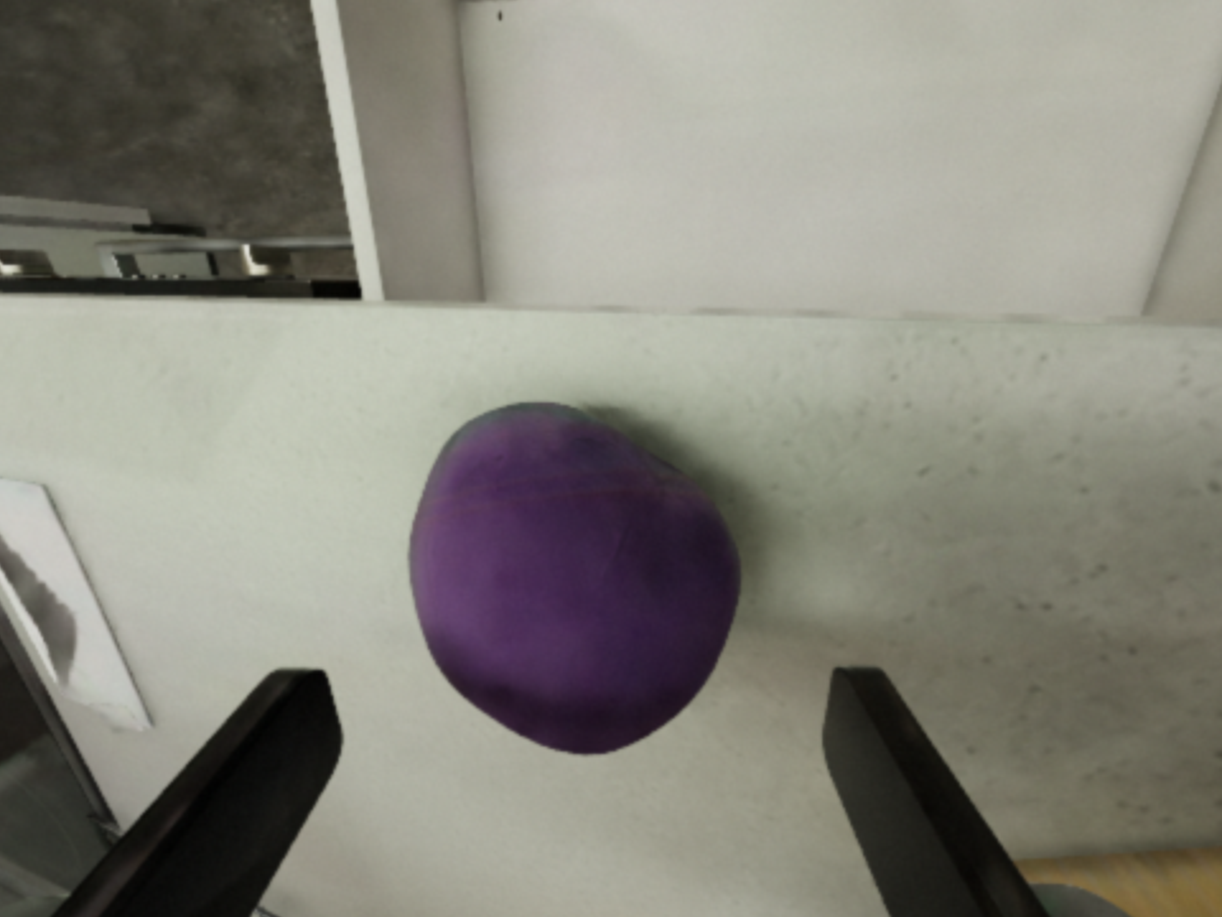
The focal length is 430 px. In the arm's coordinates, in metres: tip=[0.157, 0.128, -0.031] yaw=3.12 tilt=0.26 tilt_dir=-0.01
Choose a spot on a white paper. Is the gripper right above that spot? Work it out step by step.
White paper: pixel (59, 602)
Where the gripper would land: (642, 510)
Gap right in the picture ≈ -0.344 m
Gap up in the picture ≈ -0.111 m
Picture right, in the arm's axes = (cos(yaw), sin(yaw)) = (cos(3.12), sin(3.12)) = (-1.000, 0.022)
Picture up, in the arm's axes = (-sin(yaw), cos(yaw)) = (-0.022, -1.000)
Move = gap right × picture right + gap up × picture up = -0.344 × (-1.000, 0.022) + (-0.111) × (-0.022, -1.000) = (0.346, 0.103) m
New position = tip + move = (0.157, 0.128) + (0.346, 0.103) = (0.503, 0.231) m
Length of the move = √(0.346² + 0.103²) = 0.361 m
Lined up (within 0.02 m)? 0.361 ≥ 0.02, so no
